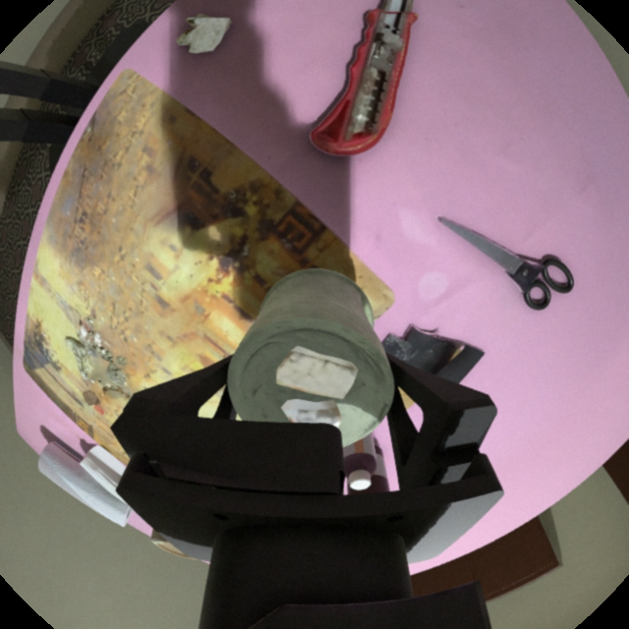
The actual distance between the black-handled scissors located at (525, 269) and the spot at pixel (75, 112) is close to 120.3 centimetres.
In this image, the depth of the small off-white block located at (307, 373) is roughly 11.7 centimetres.
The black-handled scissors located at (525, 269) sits 20.2 centimetres from the camera.
